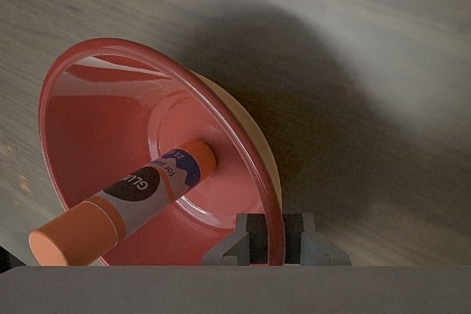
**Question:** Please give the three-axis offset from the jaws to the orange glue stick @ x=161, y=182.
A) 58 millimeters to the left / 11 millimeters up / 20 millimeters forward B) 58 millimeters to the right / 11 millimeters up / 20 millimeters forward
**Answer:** A) 58 millimeters to the left / 11 millimeters up / 20 millimeters forward

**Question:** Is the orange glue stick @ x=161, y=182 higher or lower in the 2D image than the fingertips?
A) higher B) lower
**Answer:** A) higher

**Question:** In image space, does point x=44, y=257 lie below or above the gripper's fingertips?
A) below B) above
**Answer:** A) below

